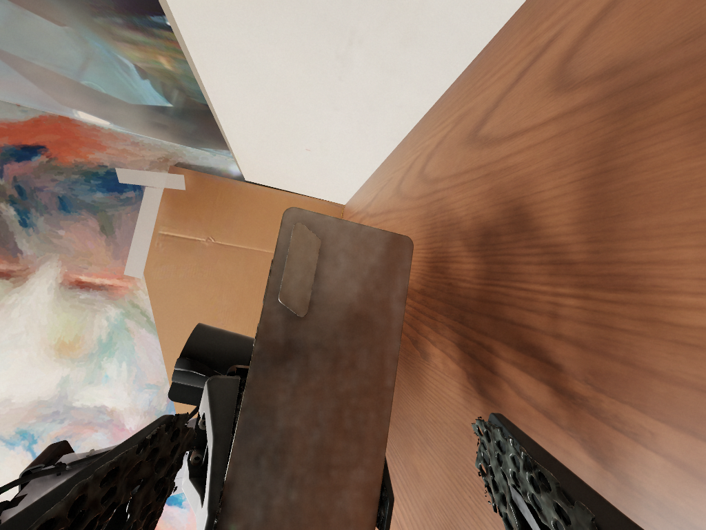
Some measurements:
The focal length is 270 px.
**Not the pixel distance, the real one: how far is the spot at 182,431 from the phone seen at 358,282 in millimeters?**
90 mm

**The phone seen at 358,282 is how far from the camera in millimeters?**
139 mm

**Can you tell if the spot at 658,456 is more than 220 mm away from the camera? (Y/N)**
N

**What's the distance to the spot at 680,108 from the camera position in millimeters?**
128 mm

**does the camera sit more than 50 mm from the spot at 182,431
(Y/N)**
Y

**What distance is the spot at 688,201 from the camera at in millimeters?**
120 mm

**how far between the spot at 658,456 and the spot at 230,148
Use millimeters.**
851 mm

